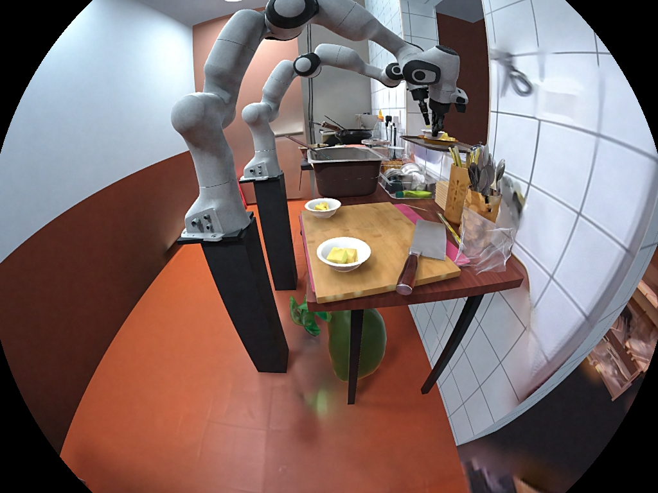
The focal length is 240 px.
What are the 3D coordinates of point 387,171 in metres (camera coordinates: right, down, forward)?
(0.226, -0.288, 0.857)

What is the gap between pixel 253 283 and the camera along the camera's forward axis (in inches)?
27.13

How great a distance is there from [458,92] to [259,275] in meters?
0.878

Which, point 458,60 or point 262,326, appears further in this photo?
point 262,326

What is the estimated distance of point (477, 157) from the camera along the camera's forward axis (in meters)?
0.509

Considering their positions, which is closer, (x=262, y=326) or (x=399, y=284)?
(x=399, y=284)

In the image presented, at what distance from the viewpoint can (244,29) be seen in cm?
35.0

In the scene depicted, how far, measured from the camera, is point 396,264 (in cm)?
43.1

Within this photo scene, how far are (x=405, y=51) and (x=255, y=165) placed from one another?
2.815 feet

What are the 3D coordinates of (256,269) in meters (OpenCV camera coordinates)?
(-0.226, 0.073, 0.712)

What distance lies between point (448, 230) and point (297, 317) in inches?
20.93

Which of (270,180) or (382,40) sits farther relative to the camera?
(270,180)

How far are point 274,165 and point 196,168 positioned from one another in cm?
63.6

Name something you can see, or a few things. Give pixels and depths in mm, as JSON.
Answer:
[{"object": "little bowl", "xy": [341, 244], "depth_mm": 456}, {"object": "basin", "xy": [361, 171], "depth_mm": 730}, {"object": "clear plastic bag", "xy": [477, 230], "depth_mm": 376}, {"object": "steel cleaver", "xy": [428, 231], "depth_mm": 532}, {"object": "spoons", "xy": [482, 174], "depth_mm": 426}]

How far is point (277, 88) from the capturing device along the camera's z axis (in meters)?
0.891

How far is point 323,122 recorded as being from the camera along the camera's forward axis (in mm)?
1229

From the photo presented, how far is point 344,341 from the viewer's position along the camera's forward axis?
2.350ft

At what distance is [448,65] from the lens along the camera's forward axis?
17.91 inches
